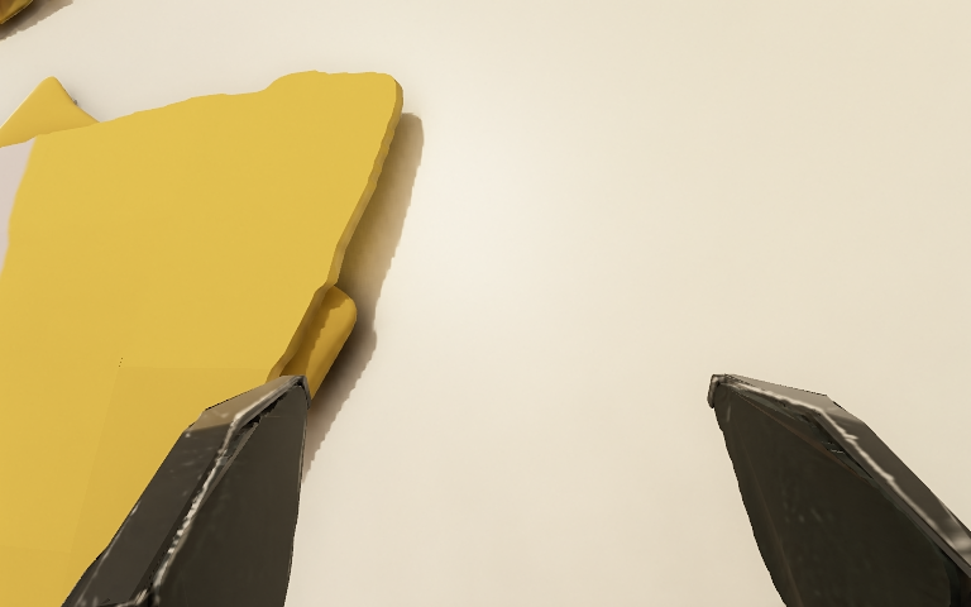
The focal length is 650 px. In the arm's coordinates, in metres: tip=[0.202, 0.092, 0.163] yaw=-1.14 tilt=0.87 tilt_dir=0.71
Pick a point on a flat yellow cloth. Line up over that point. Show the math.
Flat yellow cloth: pixel (339, 315)
Spot straight below the gripper: (585, 461)
Error right in the picture ≈ -0.072 m
Error up in the picture ≈ 0.049 m
Picture right, in the arm's axes = (cos(yaw), sin(yaw)) = (cos(-1.14), sin(-1.14)) = (0.418, -0.909)
Picture up, in the arm's axes = (-sin(yaw), cos(yaw)) = (0.909, 0.418)
Move = error right × picture right + error up × picture up = -0.072 × (0.418, -0.909) + 0.049 × (0.909, 0.418) = (0.014, 0.086) m
Goal = tip + move = (0.202, 0.092) + (0.014, 0.086) = (0.216, 0.178) m
Length of the move = √(0.014² + 0.086²) = 0.087 m
Lined up before moving (within 0.02 m)? 0.087 ≥ 0.02, so no
